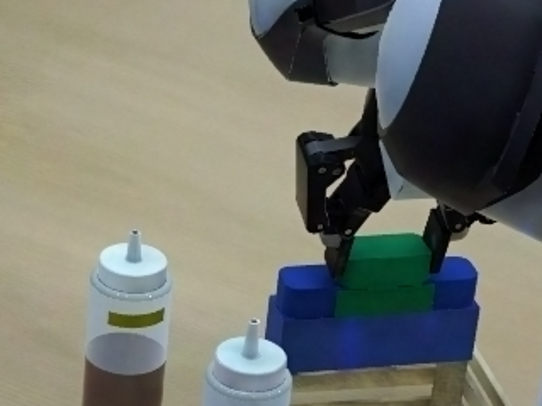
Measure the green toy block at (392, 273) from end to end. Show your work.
True size: about 5.5 cm
Endpoints: (341, 277), (429, 271)
Apparent size = sqrt((429 - 341)^2 + (277 - 271)^2) = 88 px
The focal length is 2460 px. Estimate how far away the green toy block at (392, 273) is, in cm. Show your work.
Distance = focal length * true size / apparent size = 2460 * 5.5 / 88 = 153.8 cm
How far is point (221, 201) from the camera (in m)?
1.83
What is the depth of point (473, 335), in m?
1.51
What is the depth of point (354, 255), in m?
1.47
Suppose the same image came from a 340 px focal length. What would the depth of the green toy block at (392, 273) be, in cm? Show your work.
Distance = focal length * true size / apparent size = 340 * 5.5 / 88 = 21.2 cm
